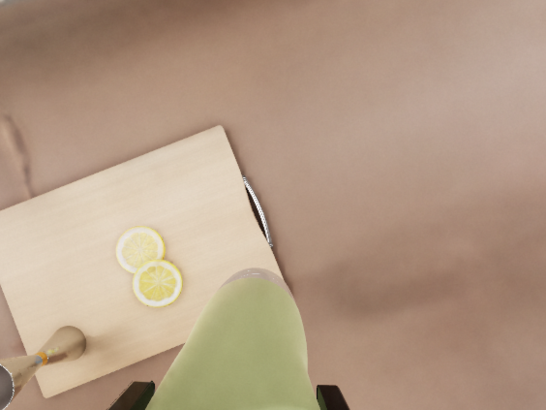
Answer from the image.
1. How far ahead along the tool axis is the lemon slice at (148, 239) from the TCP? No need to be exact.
11 in.
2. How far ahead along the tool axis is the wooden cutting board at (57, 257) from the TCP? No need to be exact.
11 in.
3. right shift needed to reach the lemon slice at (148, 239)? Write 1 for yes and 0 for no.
0
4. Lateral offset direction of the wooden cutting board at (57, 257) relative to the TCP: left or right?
Left.
